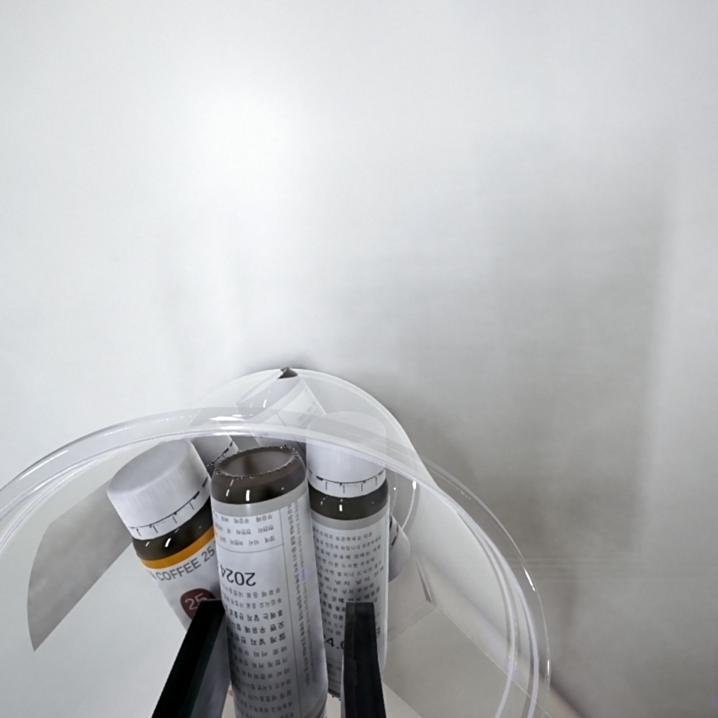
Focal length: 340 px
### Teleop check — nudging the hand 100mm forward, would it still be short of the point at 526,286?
no

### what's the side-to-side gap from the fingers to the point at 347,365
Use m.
Just about 0.016m right.

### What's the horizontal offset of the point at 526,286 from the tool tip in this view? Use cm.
Around 7.9cm right.

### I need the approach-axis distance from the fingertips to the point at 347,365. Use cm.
Roughly 5.4cm ahead of the tips.

